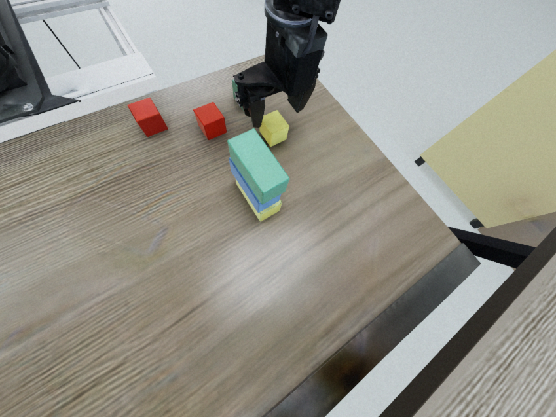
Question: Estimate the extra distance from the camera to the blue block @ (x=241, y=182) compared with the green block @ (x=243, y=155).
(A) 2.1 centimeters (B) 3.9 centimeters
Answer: B

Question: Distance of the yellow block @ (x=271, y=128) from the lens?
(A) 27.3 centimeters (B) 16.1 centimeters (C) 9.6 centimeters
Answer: A

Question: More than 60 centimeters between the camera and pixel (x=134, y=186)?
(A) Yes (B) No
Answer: B

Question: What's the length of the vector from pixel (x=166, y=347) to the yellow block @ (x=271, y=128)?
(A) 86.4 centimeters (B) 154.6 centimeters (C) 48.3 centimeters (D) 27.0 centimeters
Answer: D

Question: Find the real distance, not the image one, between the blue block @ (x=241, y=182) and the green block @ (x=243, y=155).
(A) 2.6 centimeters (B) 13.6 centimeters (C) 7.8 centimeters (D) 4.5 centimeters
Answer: D

